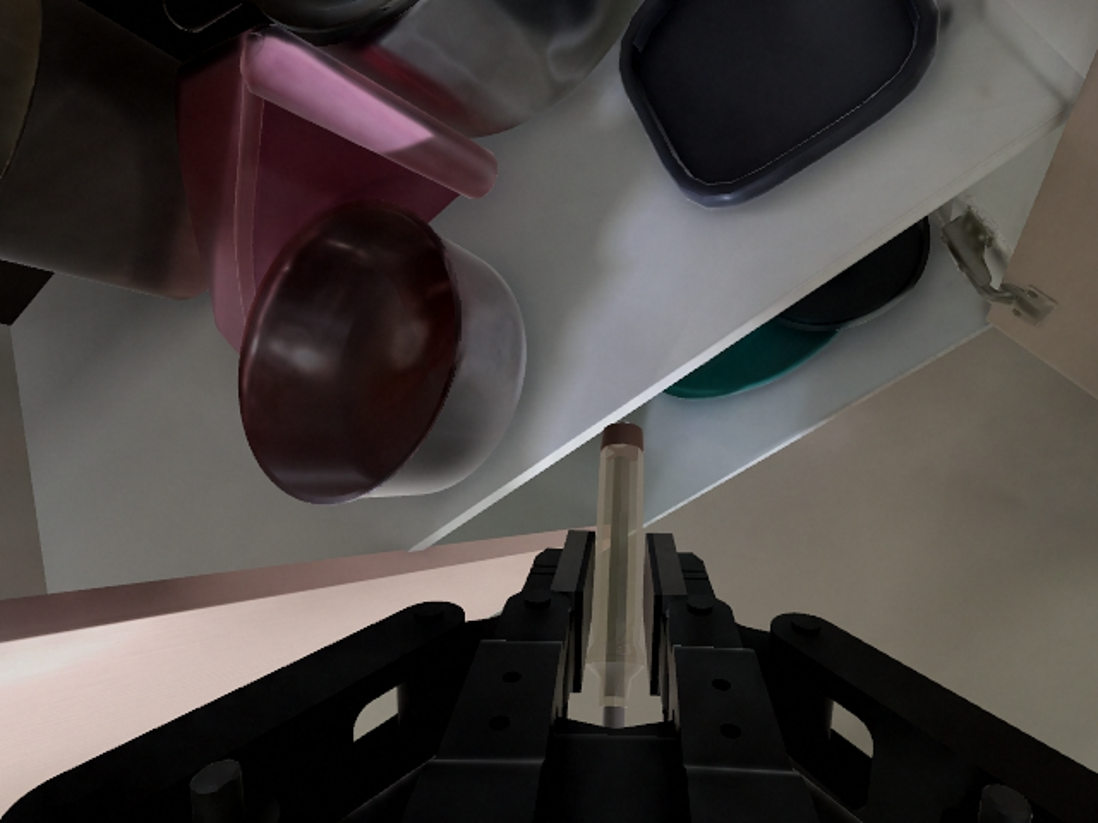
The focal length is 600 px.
The range from the camera to the small screwdriver is 15.8 centimetres.
The round metal pan @ [349, 386] lies at roughly 39.4 centimetres from the camera.
Side to side, the width of the round metal pan @ [349, 386] is about 16.9 centimetres.
The camera sees the metal door hinge at a depth of 41.9 centimetres.
